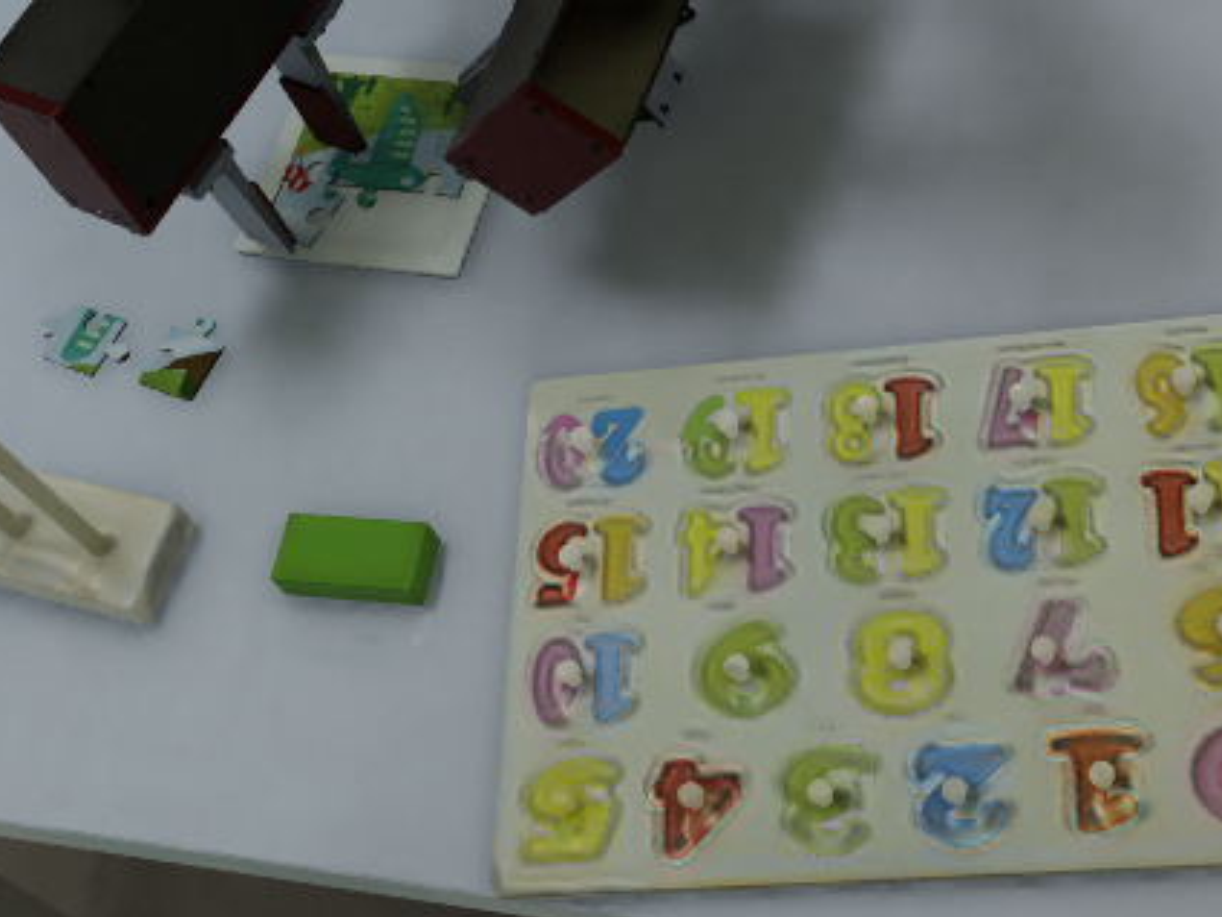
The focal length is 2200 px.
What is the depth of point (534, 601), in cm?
83.7
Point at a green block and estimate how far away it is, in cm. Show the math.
Pixel: (358, 560)
Opposite edges: (276, 552), (434, 565)
Size in pixels = √((434 − 276)² + (565 − 552)²) = 159 px
Real size ≈ 6.3 cm
Depth = focal length × real size ÷ size in pixels = 2200 × 6.3 ÷ 159 = 87.2 cm
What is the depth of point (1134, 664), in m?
0.772
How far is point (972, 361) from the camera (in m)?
0.840
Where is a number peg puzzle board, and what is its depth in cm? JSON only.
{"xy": [1148, 595], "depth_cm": 78.3}
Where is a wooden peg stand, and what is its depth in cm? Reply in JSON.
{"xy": [131, 555], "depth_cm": 87.5}
